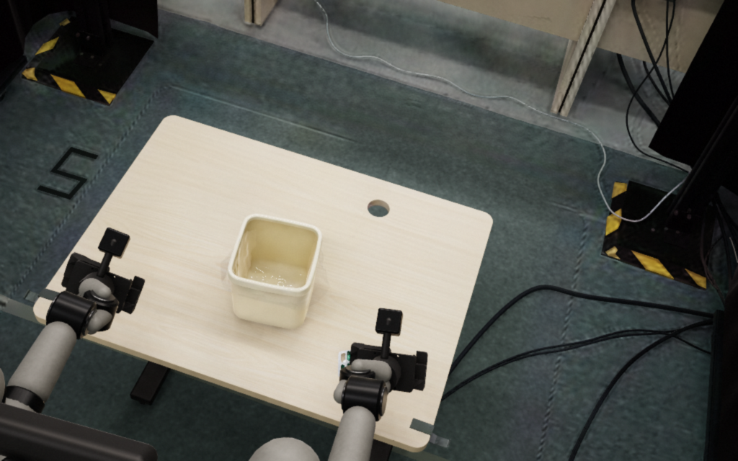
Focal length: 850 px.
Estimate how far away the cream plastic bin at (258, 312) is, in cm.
162.0
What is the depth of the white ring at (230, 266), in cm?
161.0
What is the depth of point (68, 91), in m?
2.840
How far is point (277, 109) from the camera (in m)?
2.908
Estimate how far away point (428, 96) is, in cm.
303.2
